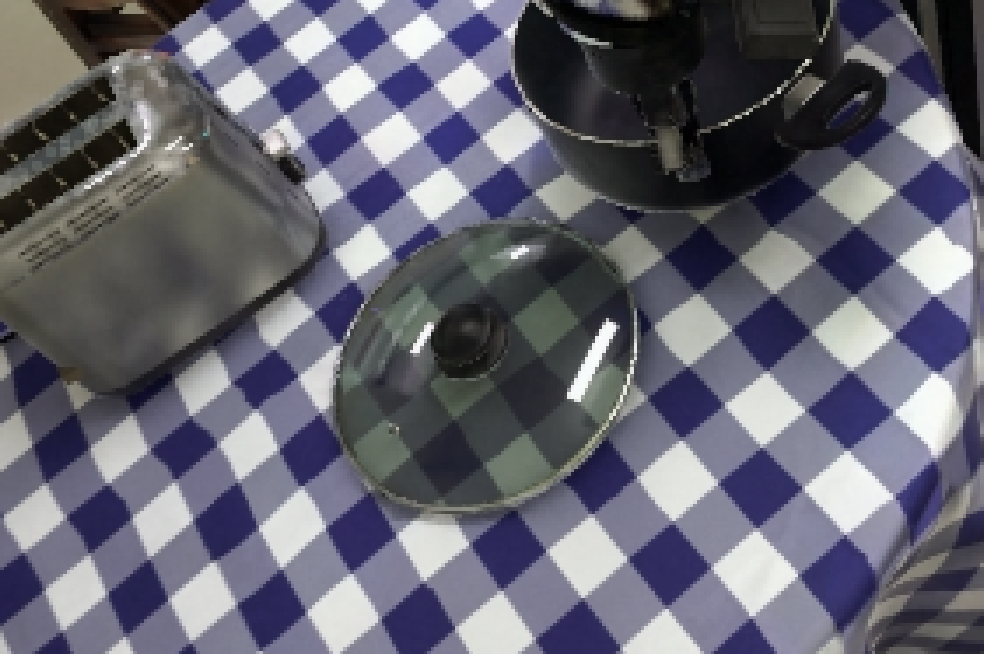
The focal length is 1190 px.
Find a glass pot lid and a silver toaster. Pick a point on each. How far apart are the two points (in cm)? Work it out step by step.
Glass pot lid: pixel (544, 347), depth ≈ 87.1 cm
Silver toaster: pixel (82, 194), depth ≈ 84.6 cm
Offset in the image plane ≈ 34.4 cm
Depth offset = 87.1 - 84.6 = 2.5 cm
Distance = √(offset in the image plane² + depth offset²) = √(34.4² + 2.5²) = 34.5 cm
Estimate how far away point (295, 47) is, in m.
1.151
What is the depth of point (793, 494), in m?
0.795
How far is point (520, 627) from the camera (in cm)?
79.7
